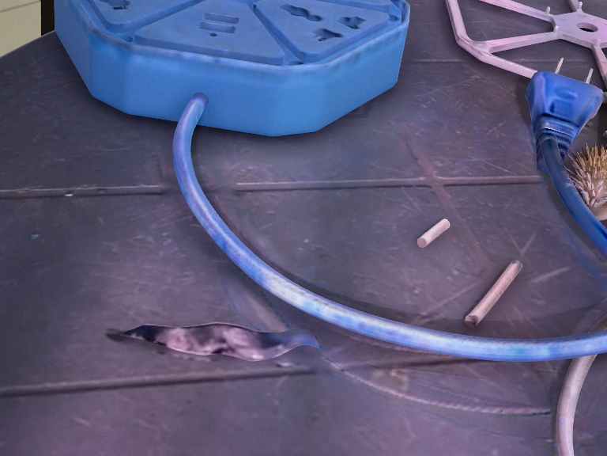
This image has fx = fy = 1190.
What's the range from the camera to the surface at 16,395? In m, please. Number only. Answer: 0.331
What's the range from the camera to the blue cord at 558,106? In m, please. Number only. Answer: 0.474
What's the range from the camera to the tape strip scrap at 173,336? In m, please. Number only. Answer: 0.357
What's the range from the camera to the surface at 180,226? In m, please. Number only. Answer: 0.409
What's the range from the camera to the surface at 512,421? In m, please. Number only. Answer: 0.346
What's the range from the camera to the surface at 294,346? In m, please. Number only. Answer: 0.357
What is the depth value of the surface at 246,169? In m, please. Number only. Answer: 0.445
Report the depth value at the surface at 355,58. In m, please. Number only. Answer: 0.470
